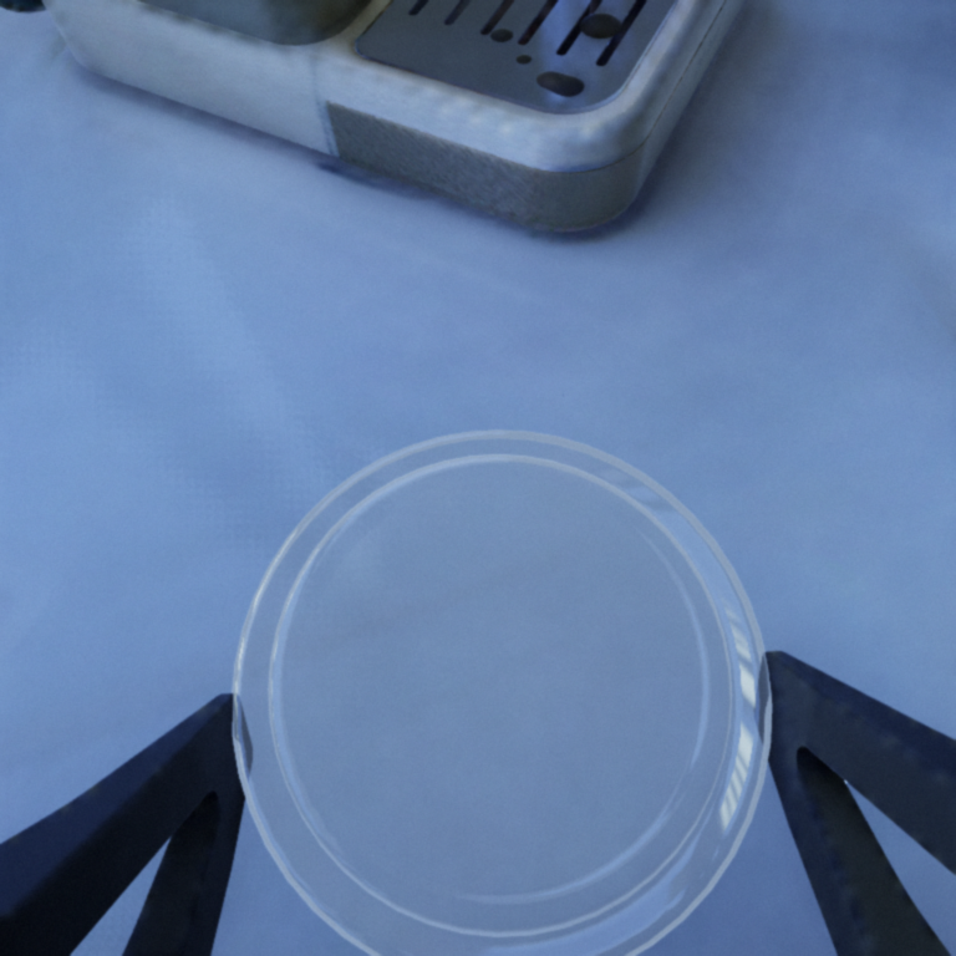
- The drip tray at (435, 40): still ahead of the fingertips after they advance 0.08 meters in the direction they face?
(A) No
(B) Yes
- (B)
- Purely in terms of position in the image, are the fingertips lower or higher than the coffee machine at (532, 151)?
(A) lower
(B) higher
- (A)
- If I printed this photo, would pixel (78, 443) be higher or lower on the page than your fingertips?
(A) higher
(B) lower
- (A)
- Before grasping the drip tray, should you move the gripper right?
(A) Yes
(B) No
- (B)
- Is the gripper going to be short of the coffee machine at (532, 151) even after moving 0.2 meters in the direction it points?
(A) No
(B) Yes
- (A)
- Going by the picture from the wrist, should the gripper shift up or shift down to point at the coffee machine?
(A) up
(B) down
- (A)
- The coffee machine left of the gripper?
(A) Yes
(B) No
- (B)
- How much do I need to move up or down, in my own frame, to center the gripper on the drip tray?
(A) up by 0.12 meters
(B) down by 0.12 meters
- (A)
